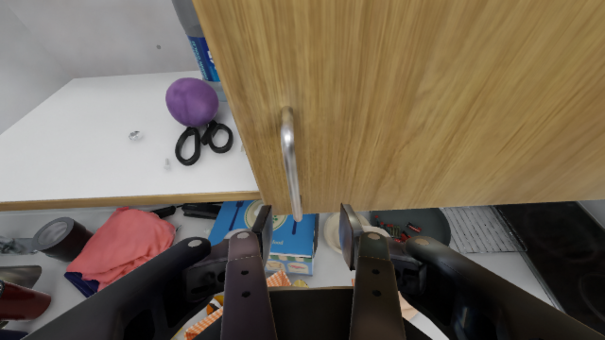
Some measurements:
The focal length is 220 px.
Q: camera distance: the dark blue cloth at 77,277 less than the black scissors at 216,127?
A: No.
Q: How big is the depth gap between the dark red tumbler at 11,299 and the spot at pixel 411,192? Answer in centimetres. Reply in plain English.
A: The gap is 35.0 cm.
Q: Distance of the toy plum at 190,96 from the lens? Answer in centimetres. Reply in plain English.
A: About 28.8 cm from the camera.
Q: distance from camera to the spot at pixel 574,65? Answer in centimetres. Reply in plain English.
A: I'd estimate 12.8 cm.
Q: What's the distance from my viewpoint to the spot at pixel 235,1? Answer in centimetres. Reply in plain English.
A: That's 10.2 cm.
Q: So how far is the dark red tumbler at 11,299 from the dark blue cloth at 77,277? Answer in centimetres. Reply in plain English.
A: roughly 13.1 cm
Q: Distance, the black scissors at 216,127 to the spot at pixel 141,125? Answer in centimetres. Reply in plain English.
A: I'd say 13.3 cm.
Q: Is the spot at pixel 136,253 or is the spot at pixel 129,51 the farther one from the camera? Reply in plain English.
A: Farther: the spot at pixel 136,253
